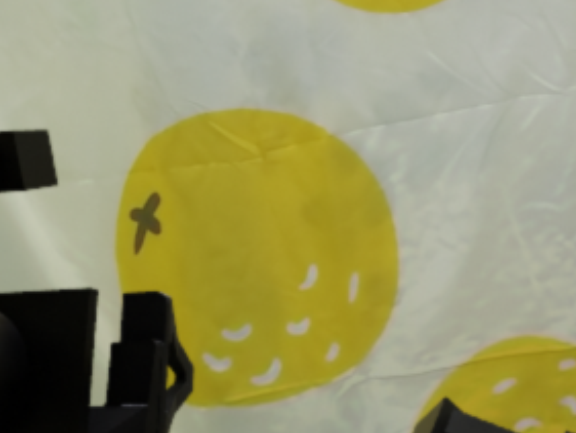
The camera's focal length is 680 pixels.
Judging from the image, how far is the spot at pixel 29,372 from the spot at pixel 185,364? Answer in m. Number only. 0.088
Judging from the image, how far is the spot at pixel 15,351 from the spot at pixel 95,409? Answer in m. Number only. 0.039
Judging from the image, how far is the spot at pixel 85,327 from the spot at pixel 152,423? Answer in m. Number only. 0.047
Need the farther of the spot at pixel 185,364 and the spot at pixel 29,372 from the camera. spot at pixel 185,364
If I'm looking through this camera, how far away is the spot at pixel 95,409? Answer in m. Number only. 0.294
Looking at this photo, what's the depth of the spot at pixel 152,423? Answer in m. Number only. 0.287
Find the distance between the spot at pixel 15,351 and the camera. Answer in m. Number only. 0.280
